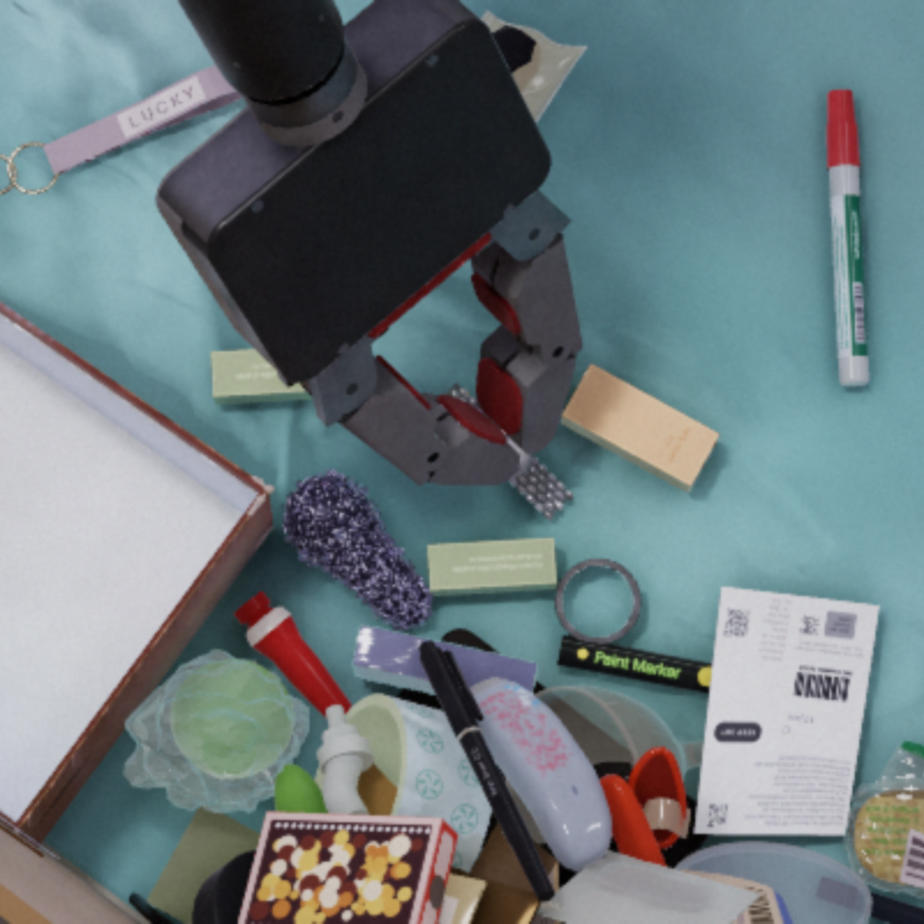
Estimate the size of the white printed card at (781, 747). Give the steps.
Real size ≈ 10.7 cm
Edge pixels: (771, 833), (800, 596)
Apparent size = √((800 − 771)² + (833 − 596)²) = 239 px
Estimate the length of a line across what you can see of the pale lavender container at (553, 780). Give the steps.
Real size ≈ 9.4 cm
Edge pixels: (489, 677), (603, 859)
Apparent size = √((603 − 489)² + (859 − 677)²) = 215 px
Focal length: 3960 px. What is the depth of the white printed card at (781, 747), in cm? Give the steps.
Depth = focal length × real size / apparent size = 3960 × 10.7 / 239 = 177.3 cm
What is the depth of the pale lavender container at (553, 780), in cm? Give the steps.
Depth = focal length × real size / apparent size = 3960 × 9.4 / 215 = 173.1 cm
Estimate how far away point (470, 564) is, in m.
1.784
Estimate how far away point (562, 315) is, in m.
1.701
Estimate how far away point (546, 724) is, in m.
1.700
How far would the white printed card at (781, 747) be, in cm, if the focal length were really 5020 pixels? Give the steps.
Depth = focal length × real size / apparent size = 5020 × 10.7 / 239 = 224.7 cm
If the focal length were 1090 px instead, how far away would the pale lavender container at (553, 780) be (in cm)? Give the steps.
Depth = focal length × real size / apparent size = 1090 × 9.4 / 215 = 47.7 cm
